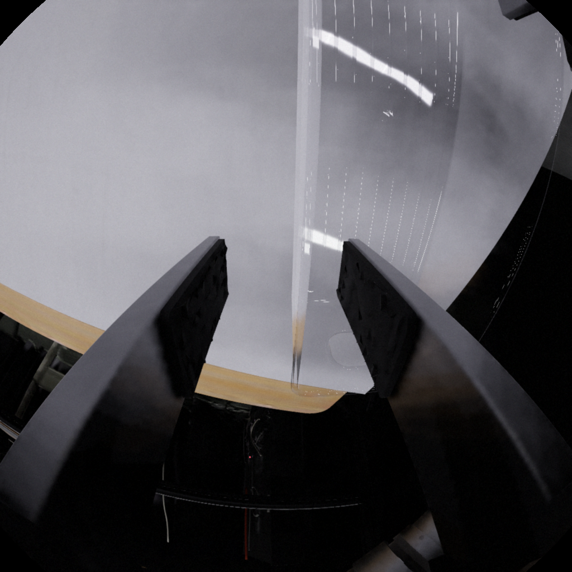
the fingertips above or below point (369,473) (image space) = Above
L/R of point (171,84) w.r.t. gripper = Left
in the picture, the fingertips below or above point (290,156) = Below
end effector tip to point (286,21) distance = 13 cm
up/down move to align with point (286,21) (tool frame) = Up: 12 cm
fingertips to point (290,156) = 7 cm
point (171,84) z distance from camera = 10 cm
